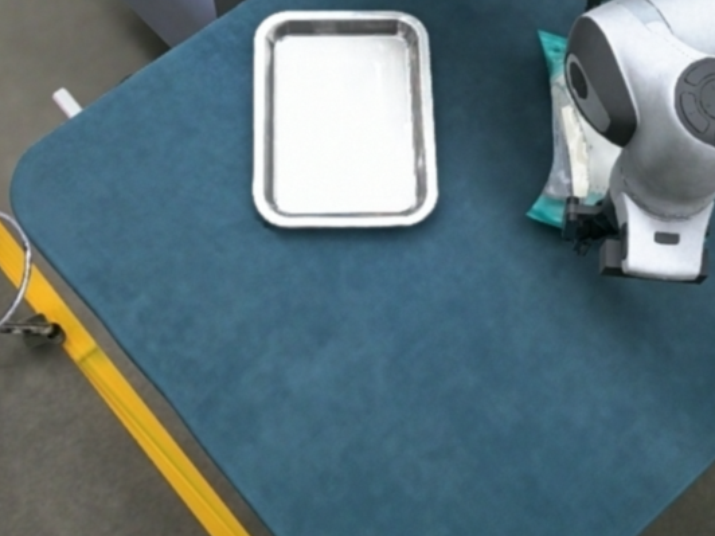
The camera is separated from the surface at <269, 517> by 108.8 cm.
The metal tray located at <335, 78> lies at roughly 125.9 cm from the camera.
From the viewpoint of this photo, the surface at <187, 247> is 118.6 cm away.
